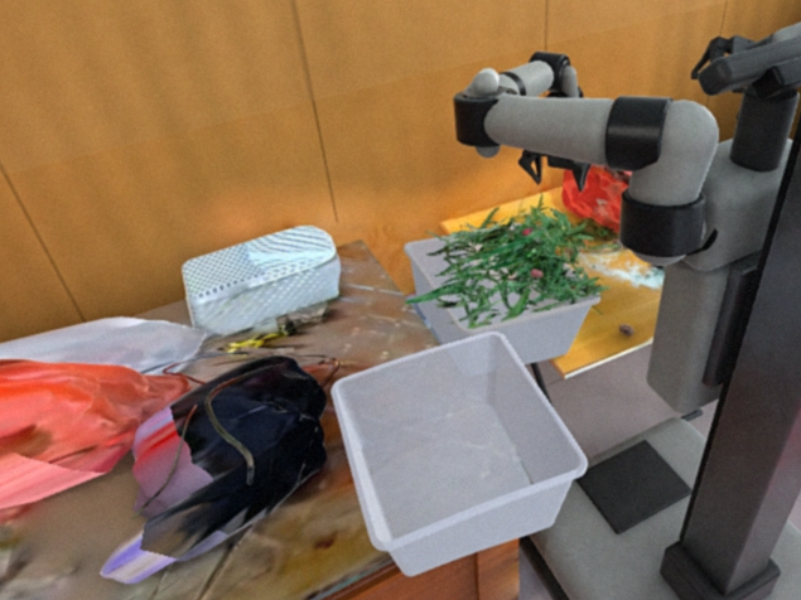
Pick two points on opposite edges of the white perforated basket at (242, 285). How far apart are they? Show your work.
Physical size: about 31.3 cm
Edge pixels: (188, 304), (337, 254)
Size in the image = sqrt((337 - 188)^2 + (304 - 254)^2) = 157 px
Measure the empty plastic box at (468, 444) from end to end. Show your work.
Physical size: about 30.2 cm
Edge pixels: (354, 485), (557, 414)
Size in the image = sqrt((557 - 354)^2 + (485 - 414)^2) = 215 px
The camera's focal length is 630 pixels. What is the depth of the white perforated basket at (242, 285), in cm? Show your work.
Distance = focal length * physical size / size in the image = 630 * 31.3 / 157 = 125.6 cm
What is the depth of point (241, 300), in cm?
128.8
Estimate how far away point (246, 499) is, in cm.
91.5
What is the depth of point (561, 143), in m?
0.751
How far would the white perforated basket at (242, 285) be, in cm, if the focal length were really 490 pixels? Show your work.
Distance = focal length * physical size / size in the image = 490 * 31.3 / 157 = 97.7 cm
